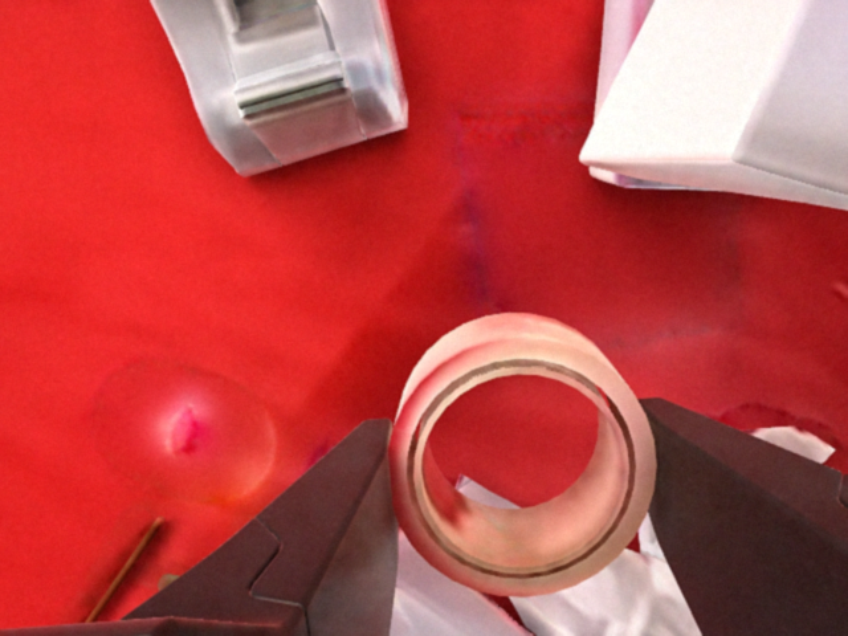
Q: How far do I need to slide sideways to line up with the long thin rod, in cm?
A: 9.7 left
Q: What's the distance to the long thin rod from the camera position, in cm? Digits only.
A: 21.8
Q: How much do I need to move up or down, in my own frame, to center the gripper on the long thin rod, in cm?
A: 8.5 down
